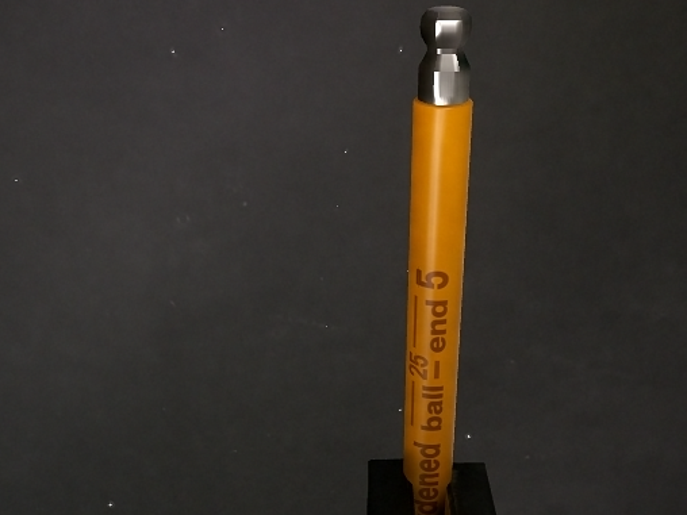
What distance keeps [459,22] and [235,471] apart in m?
0.281

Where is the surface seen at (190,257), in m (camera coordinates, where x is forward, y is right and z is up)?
(0.313, -0.056, 0.000)

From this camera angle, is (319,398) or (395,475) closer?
(395,475)

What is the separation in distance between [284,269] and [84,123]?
8.6 cm

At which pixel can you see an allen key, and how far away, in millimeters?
[440, 361], 124 millimeters

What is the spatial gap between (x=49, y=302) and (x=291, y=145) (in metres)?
0.110

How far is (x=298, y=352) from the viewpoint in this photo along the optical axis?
32.9 centimetres

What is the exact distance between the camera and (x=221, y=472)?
354mm

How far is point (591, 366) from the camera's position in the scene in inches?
12.99

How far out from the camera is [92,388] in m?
0.338

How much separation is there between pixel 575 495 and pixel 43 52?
0.873ft

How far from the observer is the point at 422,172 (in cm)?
11.3

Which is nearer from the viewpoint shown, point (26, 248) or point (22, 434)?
point (26, 248)

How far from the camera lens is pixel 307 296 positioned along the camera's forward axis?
31.9 centimetres

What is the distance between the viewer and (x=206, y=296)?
0.320 m

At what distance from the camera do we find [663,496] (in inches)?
14.02

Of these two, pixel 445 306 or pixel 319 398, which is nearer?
pixel 445 306

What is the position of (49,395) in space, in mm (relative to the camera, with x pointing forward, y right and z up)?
(339, -115, -54)
